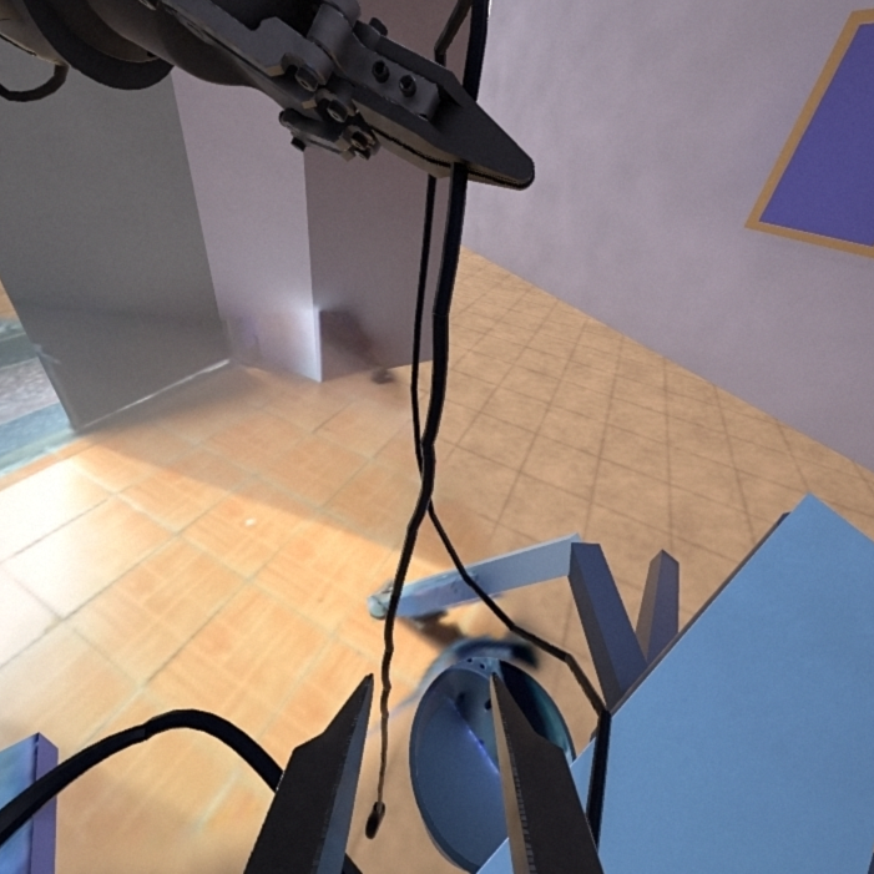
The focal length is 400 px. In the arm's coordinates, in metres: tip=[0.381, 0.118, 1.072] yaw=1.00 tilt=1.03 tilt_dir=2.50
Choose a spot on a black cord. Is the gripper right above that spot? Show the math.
Black cord: at (458, 207)
Where the gripper would land: below the picture
Error right in the picture ≈ -0.007 m
Error up in the picture ≈ 0.086 m
Picture right, in the arm's axes = (cos(yaw), sin(yaw)) = (cos(1.00), sin(1.00)) = (0.540, 0.841)
Picture up, in the arm's axes = (-sin(yaw), cos(yaw)) = (-0.841, 0.540)
Move = error right × picture right + error up × picture up = -0.007 × (0.540, 0.841) + 0.086 × (-0.841, 0.540) = (-0.076, 0.041) m
Target = tip + move = (0.381, 0.118) + (-0.076, 0.041) = (0.305, 0.159) m
Distance to move = √((-0.076)² + 0.041²) = 0.086 m
Lined up (within 0.02 m)? 0.086 ≥ 0.02, so no
